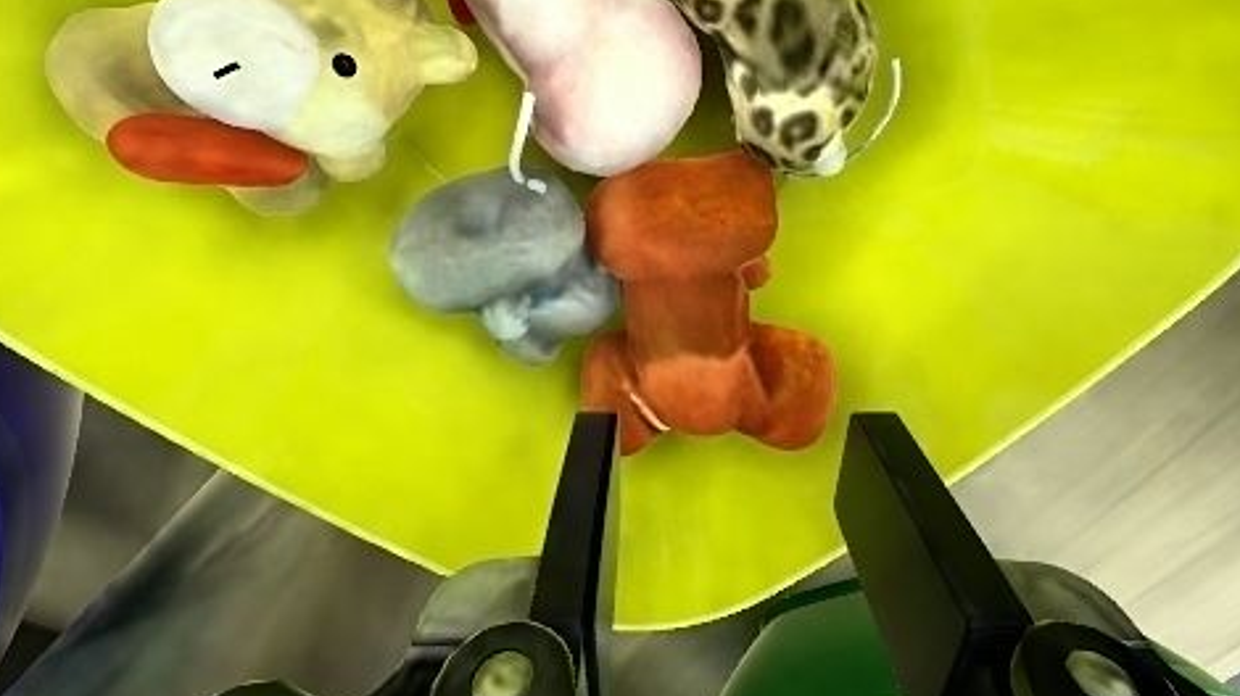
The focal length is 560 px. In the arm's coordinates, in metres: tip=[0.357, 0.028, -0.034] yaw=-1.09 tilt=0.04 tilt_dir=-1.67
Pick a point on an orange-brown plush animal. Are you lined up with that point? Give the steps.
Orange-brown plush animal: pixel (713, 367)
Where the gripper would land: (702, 336)
Offset right in the picture ≈ 0.002 m
Offset up in the picture ≈ -0.007 m
Picture right, in the arm's axes = (cos(yaw), sin(yaw)) = (cos(-1.09), sin(-1.09)) = (0.462, -0.887)
Picture up, in the arm's axes = (-sin(yaw), cos(yaw)) = (0.887, 0.462)
Move = offset right * picture right + offset up * picture up = 0.002 * (0.462, -0.887) + (-0.007) * (0.887, 0.462) = (-0.005, -0.005) m
New position = tip + move = (0.357, 0.028) + (-0.005, -0.005) = (0.352, 0.023) m
Distance to move = sqrt((-0.005)^2 + (-0.005)^2) = 0.007 m
Lined up (within 0.02 m)? 0.007 < 0.02, so yes
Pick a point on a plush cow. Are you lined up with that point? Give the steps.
Plush cow: pixel (275, 130)
Where the gripper would land: (702, 336)
Offset right in the picture ≈ -0.075 m
Offset up in the picture ≈ 0.048 m
Picture right, in the arm's axes = (cos(yaw), sin(yaw)) = (cos(-1.09), sin(-1.09)) = (0.462, -0.887)
Picture up, in the arm's axes = (-sin(yaw), cos(yaw)) = (0.887, 0.462)
Move = offset right * picture right + offset up * picture up = -0.075 * (0.462, -0.887) + 0.048 * (0.887, 0.462) = (0.008, 0.089) m
New position = tip + move = (0.357, 0.028) + (0.008, 0.089) = (0.365, 0.117) m
Distance to move = sqrt(0.008^2 + 0.089^2) = 0.089 m
Lined up (within 0.02 m)? 0.089 >= 0.02, so no
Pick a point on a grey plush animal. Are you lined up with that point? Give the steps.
Grey plush animal: pixel (518, 283)
Where the gripper would land: (702, 336)
Offset right in the picture ≈ -0.042 m
Offset up in the picture ≈ 0.013 m
Picture right, in the arm's axes = (cos(yaw), sin(yaw)) = (cos(-1.09), sin(-1.09)) = (0.462, -0.887)
Picture up, in the arm's axes = (-sin(yaw), cos(yaw)) = (0.887, 0.462)
Move = offset right * picture right + offset up * picture up = -0.042 * (0.462, -0.887) + 0.013 * (0.887, 0.462) = (-0.008, 0.043) m
New position = tip + move = (0.357, 0.028) + (-0.008, 0.043) = (0.349, 0.071) m
Distance to move = sqrt((-0.008)^2 + 0.043^2) = 0.044 m
Lined up (within 0.02 m)? 0.044 >= 0.02, so no
